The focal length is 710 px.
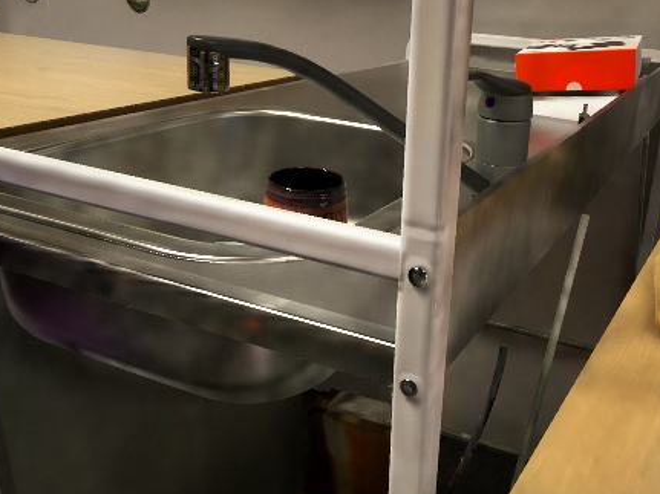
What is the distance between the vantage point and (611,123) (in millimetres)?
706

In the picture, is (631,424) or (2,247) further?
(2,247)

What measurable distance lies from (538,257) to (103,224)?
0.318m

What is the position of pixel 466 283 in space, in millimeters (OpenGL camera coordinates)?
(77, -21, -395)

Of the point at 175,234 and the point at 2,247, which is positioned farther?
the point at 175,234

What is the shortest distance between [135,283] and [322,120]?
1.588ft

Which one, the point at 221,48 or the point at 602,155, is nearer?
the point at 221,48

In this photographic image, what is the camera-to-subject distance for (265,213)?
1.227ft

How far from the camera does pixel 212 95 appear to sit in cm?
103.0

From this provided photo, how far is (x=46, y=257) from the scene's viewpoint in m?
0.496

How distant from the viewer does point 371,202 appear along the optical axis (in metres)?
0.890

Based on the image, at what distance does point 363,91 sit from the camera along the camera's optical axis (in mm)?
1099

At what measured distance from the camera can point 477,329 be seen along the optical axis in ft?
1.417

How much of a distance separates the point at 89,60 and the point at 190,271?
920 mm

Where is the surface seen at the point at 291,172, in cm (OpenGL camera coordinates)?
(-4.3, 8.7, -83.7)

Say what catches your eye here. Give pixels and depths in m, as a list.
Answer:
- faucet [212,77]: 0.401 m

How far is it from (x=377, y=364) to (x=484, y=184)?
0.763ft

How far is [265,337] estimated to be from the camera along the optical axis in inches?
16.35
